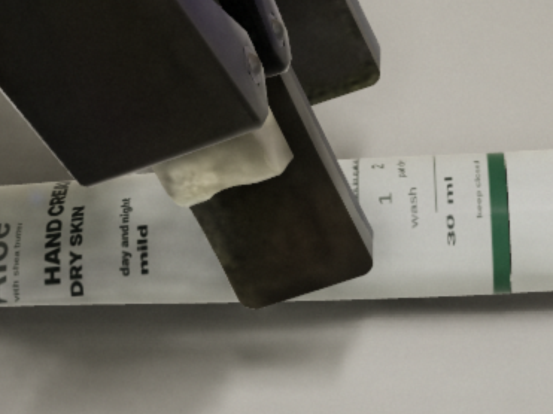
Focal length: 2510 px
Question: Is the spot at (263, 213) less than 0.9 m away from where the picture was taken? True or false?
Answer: True.

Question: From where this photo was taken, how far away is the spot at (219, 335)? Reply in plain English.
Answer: Maybe 0.396 m.

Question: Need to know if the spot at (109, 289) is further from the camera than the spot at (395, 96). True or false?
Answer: False.

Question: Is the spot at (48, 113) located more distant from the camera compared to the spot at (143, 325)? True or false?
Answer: False.

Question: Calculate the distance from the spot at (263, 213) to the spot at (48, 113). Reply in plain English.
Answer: 0.054 m or so.

